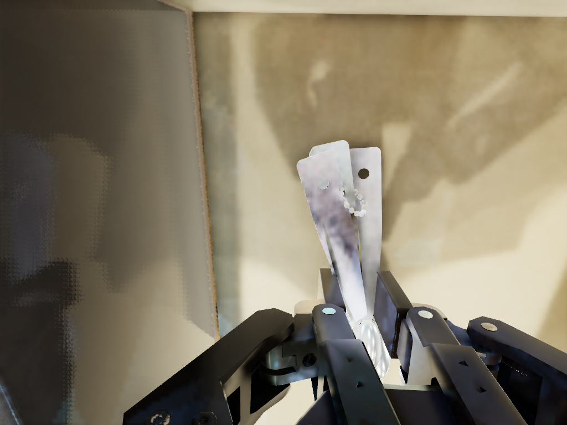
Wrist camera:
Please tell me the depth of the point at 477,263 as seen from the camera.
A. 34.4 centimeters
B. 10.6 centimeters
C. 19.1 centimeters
C

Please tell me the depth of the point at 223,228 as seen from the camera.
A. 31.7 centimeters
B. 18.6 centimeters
B

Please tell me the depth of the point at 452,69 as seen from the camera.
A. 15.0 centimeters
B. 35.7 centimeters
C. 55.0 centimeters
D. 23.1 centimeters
A

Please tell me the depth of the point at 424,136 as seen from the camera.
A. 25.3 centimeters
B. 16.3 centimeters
B

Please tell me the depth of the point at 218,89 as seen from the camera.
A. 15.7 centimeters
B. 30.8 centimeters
A

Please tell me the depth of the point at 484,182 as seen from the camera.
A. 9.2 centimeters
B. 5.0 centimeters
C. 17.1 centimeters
C

